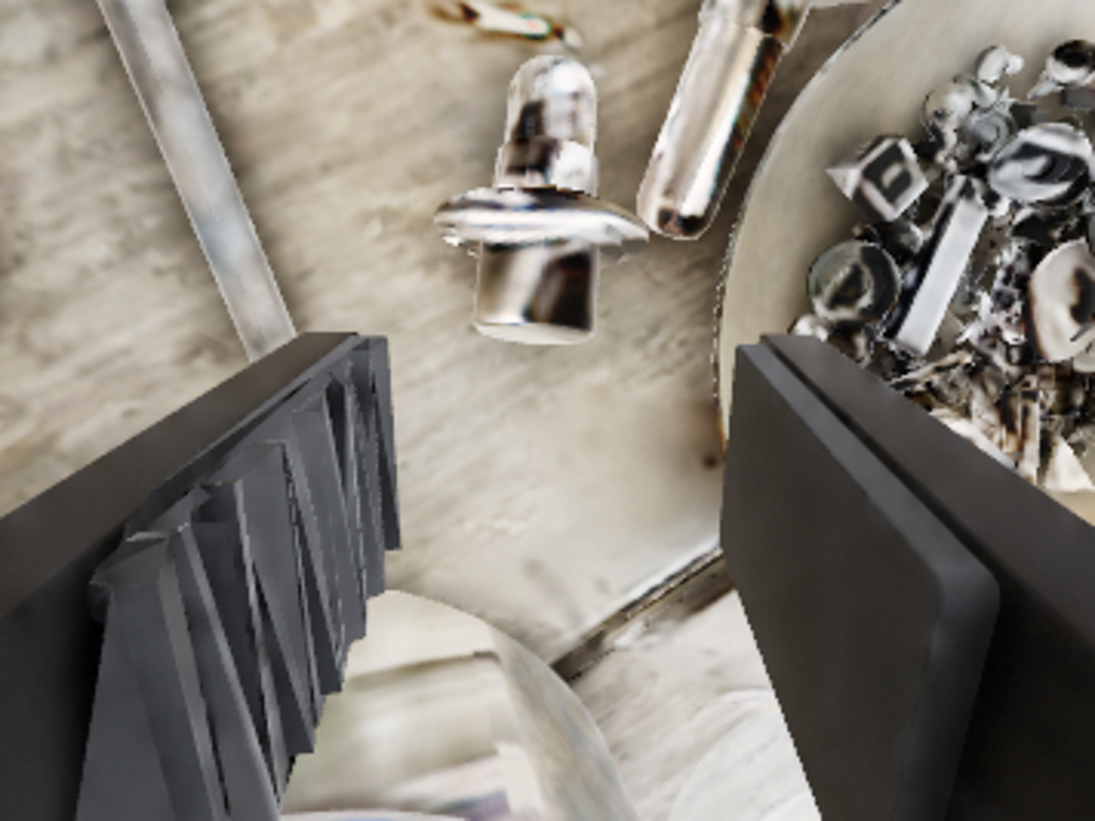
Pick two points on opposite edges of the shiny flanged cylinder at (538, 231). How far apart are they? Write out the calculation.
True size ≈ 4.1 cm
Opposite edges: (480, 332), (593, 138)
Size in the image = √((593 − 480)² + (332 − 138)²) = 225 px
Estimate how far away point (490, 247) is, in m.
0.113
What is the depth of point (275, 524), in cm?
4.9
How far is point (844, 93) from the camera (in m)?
0.134
